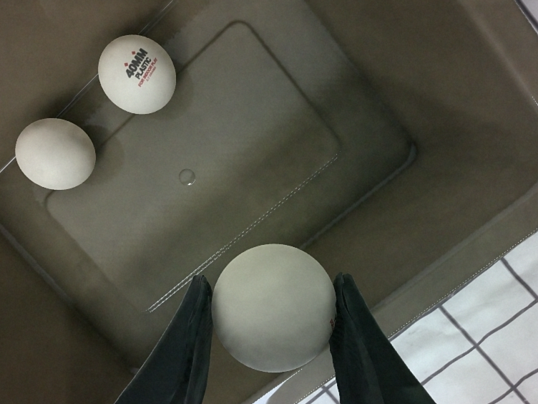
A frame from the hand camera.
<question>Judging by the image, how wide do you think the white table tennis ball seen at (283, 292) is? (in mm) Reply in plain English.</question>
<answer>The physical width of the white table tennis ball seen at (283, 292) comes out to 38 mm.</answer>
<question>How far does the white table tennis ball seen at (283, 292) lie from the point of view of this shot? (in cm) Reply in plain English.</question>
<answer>The estimated depth of the white table tennis ball seen at (283, 292) from the camera is 10.6 cm.</answer>
